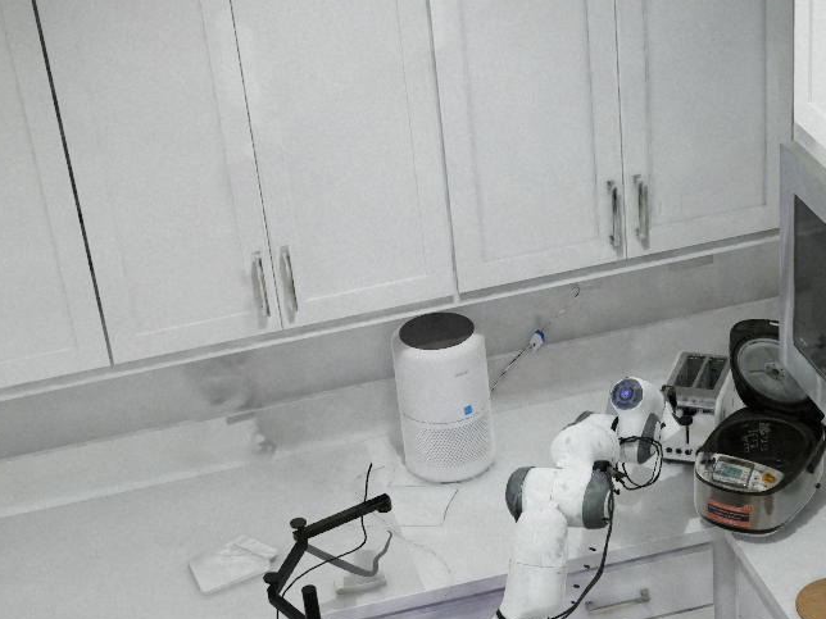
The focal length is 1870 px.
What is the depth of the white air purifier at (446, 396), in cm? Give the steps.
True size ≈ 21.5 cm
Endpoints: (399, 402), (489, 391)
Size in the image = sqrt((489 - 399)^2 + (402 - 391)^2) = 91 px
Depth = focal length * true size / size in the image = 1870 * 21.5 / 91 = 441.8 cm
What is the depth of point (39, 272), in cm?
391.3
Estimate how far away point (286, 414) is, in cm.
457.2
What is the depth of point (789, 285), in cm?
360.7
